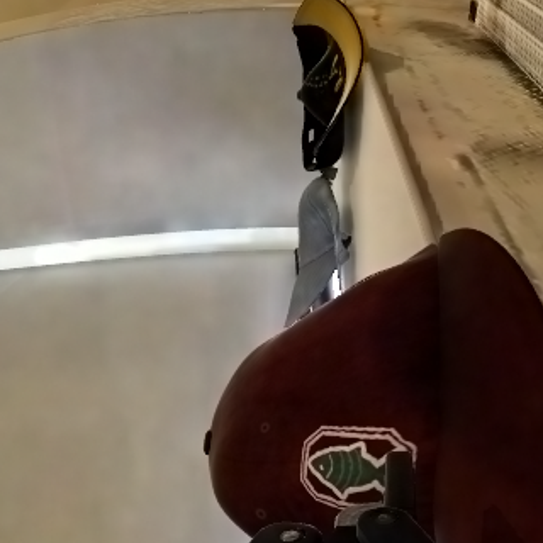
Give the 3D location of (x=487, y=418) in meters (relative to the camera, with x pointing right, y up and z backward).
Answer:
(0.068, -0.045, -0.168)

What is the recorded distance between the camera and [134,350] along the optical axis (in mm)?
870

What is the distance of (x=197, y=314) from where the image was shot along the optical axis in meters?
0.93

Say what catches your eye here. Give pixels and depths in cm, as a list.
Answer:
- blue-grey cap [324,233]: 72.1 cm

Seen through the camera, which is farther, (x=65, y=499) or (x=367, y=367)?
(x=65, y=499)

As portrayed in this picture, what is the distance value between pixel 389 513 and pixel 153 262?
0.99 meters

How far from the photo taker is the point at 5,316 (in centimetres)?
97.2

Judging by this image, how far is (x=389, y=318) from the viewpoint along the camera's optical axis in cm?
22.9

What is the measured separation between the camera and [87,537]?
59.5 cm

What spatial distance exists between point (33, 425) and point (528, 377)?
748 millimetres

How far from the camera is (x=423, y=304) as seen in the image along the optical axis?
0.737 feet

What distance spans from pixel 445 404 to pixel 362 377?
0.04m

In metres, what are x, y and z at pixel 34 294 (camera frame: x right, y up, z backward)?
(-0.436, -0.024, -1.016)

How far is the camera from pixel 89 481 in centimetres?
66.2

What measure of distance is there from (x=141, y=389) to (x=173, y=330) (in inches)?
5.30

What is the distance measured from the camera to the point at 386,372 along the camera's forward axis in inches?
8.63
